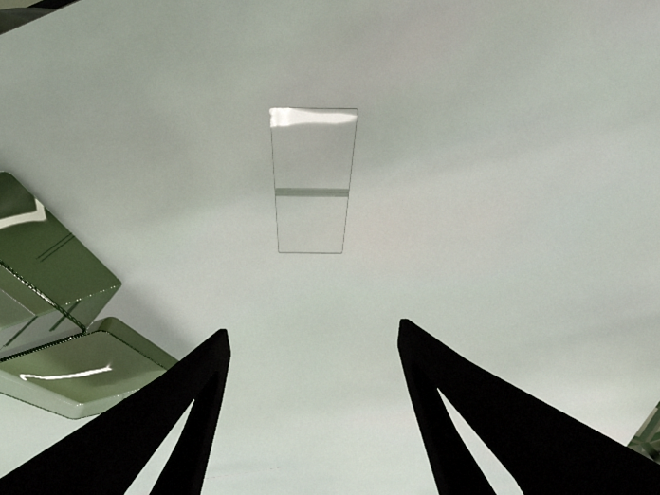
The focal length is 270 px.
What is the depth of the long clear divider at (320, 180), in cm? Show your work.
Physical size ≈ 5.1 cm
Edge pixels: (274, 180), (350, 180)
Apparent size = 350 − 274 = 76 px
Distance = focal length × physical size ÷ apparent size = 270 × 5.1 ÷ 76 = 18.1 cm
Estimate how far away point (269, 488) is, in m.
0.490
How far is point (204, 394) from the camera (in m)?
0.093
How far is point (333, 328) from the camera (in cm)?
26.3
